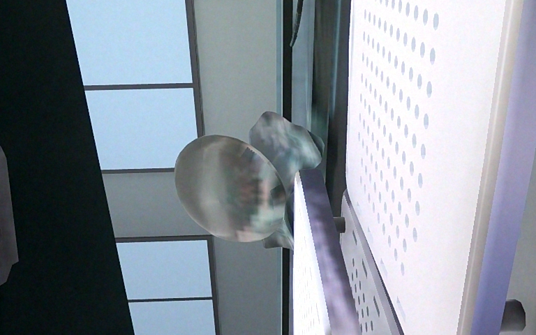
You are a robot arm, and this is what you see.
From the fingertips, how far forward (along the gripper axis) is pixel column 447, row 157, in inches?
~0.7 in
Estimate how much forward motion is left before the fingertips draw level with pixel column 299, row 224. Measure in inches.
~4.1 in
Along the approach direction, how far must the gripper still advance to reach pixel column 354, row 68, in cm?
~10.7 cm
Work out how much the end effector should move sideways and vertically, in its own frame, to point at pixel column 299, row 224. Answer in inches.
Right by 0.3 in and down by 2.4 in
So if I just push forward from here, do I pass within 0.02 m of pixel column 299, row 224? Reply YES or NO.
NO
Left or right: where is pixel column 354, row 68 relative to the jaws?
Right
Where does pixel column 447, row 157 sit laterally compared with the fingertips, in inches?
Right by 1.2 in
